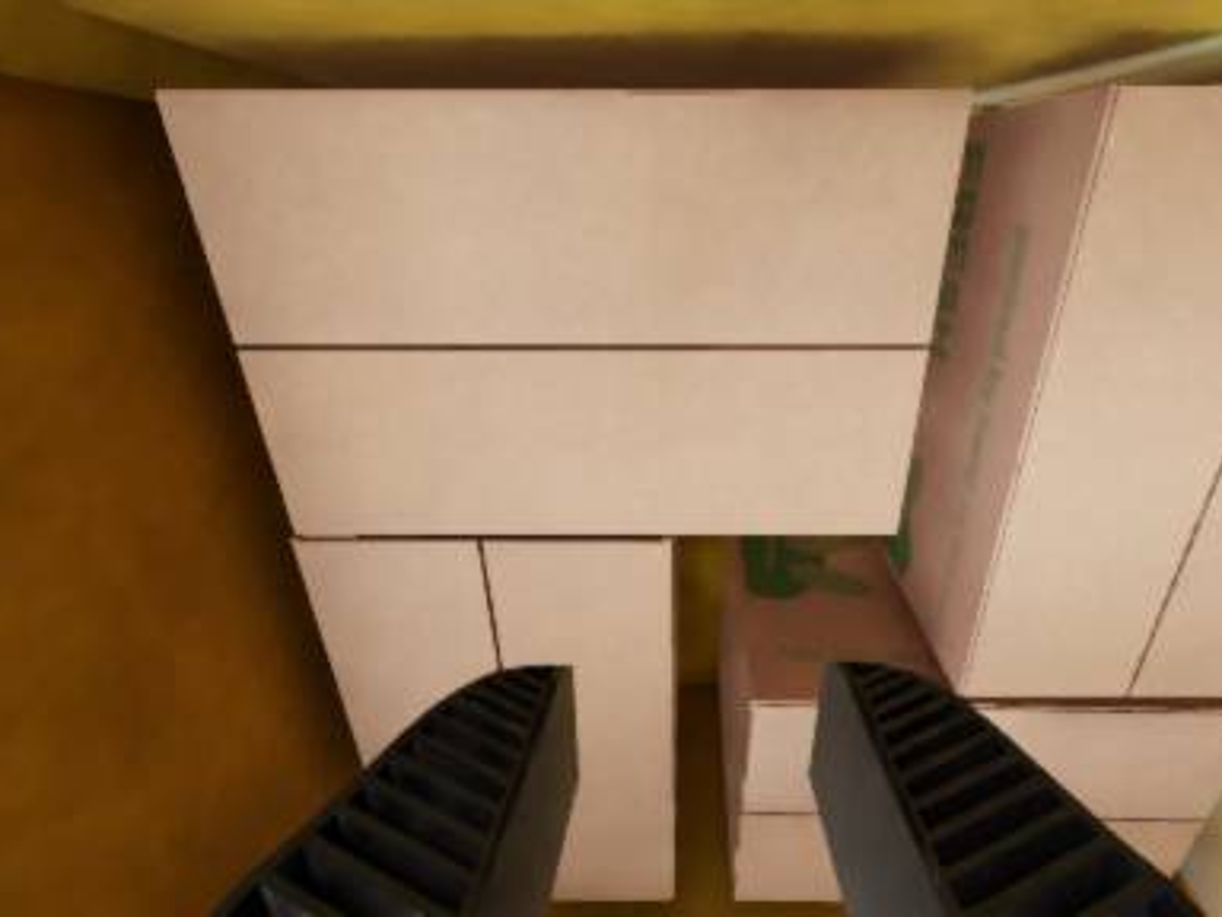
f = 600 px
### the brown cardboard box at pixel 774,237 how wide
About 4.4 inches.

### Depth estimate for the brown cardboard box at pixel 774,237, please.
About 5.5 inches.

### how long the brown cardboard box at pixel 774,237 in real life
About 6.9 inches.

